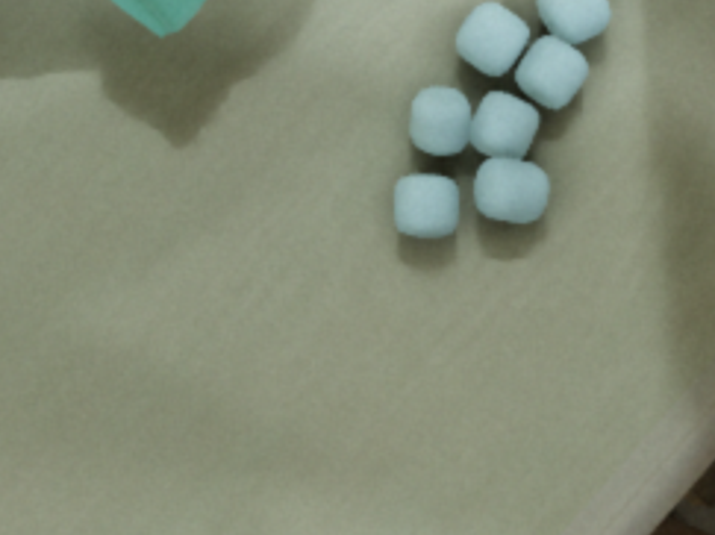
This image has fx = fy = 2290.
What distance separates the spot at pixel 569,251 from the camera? ~866 mm
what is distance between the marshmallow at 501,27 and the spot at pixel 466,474 ~167 mm
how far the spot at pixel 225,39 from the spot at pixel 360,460 ~166 mm
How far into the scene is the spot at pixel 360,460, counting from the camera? ~857 mm
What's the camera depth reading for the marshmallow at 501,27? ~849 mm
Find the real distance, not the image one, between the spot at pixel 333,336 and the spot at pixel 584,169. ~114 mm
